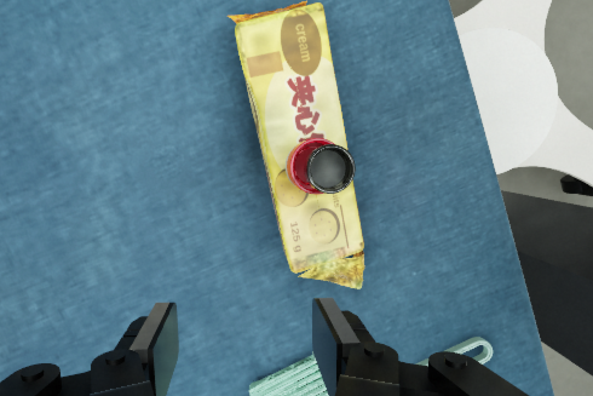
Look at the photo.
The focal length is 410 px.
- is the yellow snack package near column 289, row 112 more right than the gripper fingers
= Yes
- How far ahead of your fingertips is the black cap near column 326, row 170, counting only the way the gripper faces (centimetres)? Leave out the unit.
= 10
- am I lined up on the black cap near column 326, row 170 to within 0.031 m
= No
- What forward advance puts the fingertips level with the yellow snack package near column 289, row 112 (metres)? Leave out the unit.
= 0.12
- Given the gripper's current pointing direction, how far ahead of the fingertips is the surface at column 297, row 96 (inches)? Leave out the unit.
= 5
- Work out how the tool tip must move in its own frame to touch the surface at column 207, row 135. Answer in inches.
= left 1; up 3; forward 7
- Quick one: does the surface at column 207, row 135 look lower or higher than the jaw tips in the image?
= Higher
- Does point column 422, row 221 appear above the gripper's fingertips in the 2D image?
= Yes
